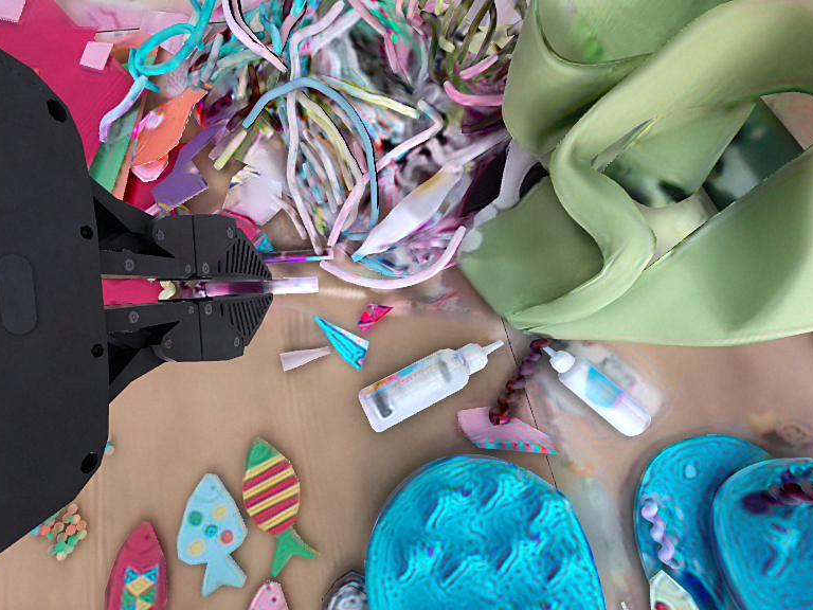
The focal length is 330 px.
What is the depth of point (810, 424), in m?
0.270
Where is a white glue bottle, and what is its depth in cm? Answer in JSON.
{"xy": [420, 387], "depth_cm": 22.1}
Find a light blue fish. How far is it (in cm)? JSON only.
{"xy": [220, 518], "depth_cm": 21.7}
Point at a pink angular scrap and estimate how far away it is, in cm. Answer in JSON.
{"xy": [515, 431], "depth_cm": 24.6}
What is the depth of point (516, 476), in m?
0.205
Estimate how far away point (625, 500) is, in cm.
24.3
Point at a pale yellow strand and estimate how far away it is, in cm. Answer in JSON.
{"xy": [350, 88], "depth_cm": 25.7}
